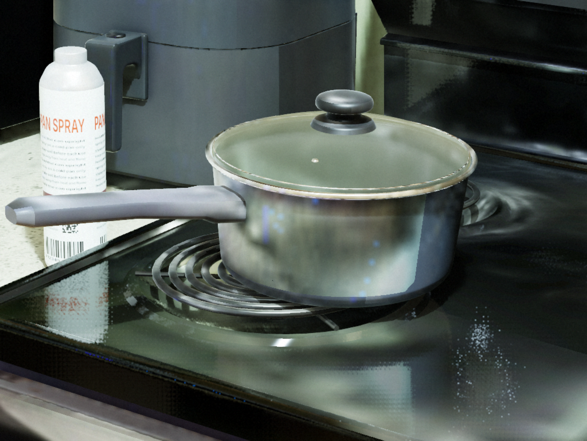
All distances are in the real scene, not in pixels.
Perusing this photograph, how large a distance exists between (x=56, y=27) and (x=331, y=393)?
68.6cm

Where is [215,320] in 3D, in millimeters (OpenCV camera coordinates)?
(-57, 73, 1270)

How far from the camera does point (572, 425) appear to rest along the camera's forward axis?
3.486 feet

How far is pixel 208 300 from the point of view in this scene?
1213 millimetres

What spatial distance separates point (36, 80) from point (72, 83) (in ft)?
1.417

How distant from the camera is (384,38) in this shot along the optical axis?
166.1cm

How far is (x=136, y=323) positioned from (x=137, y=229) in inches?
7.21

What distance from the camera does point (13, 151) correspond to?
69.99 inches

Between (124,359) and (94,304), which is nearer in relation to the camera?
(124,359)

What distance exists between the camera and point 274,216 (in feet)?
3.845

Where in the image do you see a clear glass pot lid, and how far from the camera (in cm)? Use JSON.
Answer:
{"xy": [390, 157], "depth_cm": 118.7}

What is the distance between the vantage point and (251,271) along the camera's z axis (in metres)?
1.204

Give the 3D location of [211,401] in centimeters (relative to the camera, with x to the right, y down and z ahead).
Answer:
(-5.2, 11.5, 109.6)

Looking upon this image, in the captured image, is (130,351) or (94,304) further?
(94,304)

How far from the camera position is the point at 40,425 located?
1188 mm

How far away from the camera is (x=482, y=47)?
5.308 ft

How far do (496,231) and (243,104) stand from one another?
301 mm

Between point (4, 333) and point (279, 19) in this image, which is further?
point (279, 19)
